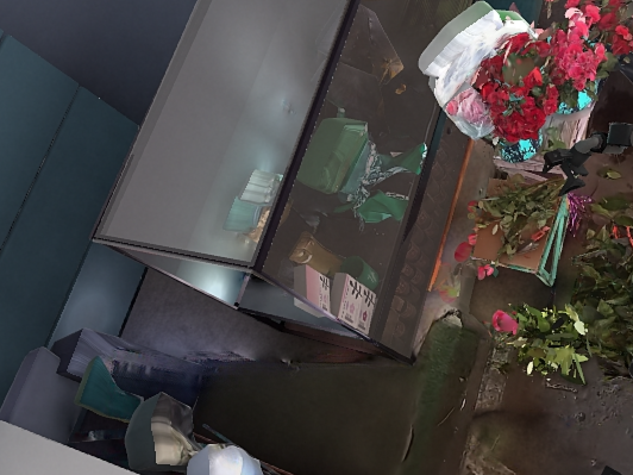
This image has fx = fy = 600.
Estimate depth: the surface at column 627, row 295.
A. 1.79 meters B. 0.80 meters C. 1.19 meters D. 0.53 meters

A

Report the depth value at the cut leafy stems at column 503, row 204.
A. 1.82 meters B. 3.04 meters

A

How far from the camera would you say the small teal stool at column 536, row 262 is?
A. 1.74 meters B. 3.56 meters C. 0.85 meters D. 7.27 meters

A

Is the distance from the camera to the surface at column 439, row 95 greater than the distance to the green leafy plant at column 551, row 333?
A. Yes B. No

B

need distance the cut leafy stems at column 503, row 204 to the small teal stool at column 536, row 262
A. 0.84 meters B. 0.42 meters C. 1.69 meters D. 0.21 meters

D

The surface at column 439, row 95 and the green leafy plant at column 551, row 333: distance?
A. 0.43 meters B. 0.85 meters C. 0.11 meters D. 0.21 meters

B

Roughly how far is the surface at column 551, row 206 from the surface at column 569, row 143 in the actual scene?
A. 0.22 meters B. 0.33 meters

A

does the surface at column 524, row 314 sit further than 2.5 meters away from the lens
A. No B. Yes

A

